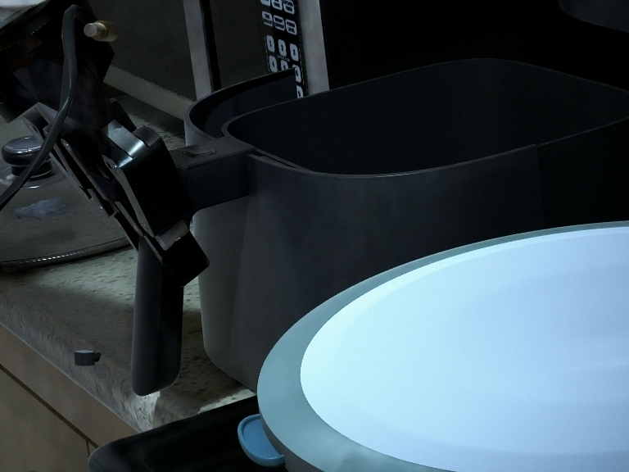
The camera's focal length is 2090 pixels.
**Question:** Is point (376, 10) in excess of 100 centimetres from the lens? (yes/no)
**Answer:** yes

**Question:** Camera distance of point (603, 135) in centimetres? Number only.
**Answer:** 113.3

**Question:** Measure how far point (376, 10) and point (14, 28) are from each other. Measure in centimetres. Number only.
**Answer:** 42.8

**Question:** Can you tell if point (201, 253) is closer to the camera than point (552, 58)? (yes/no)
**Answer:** yes

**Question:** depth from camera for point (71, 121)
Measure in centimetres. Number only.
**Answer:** 106.1

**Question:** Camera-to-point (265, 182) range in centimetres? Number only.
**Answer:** 111.0

